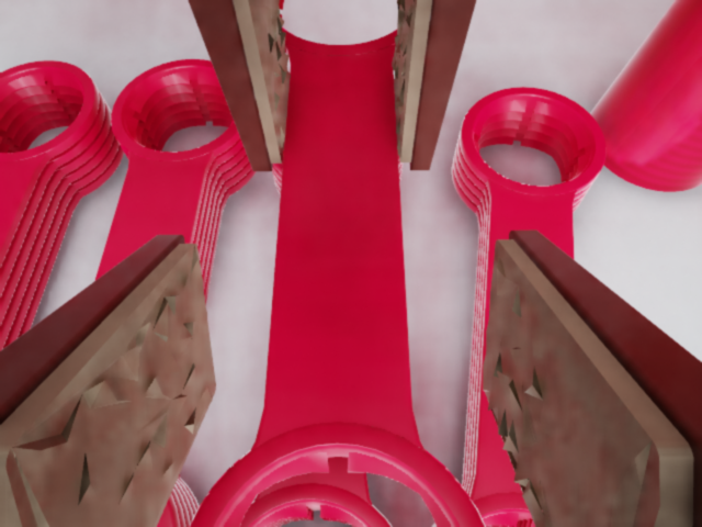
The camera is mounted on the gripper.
Which has more distance from the camera: the flat red bar at (x=329, y=169) or the point at (x=505, y=129)?
My answer is the point at (x=505, y=129).
Which has more distance from the camera: the point at (x=434, y=18) or the point at (x=35, y=279)?
My answer is the point at (x=35, y=279).
Which has more distance from the camera: the point at (x=236, y=18) or the point at (x=195, y=119)?
My answer is the point at (x=195, y=119).
Which has more distance from the camera: the point at (x=418, y=7) or the point at (x=173, y=167)?
My answer is the point at (x=173, y=167).
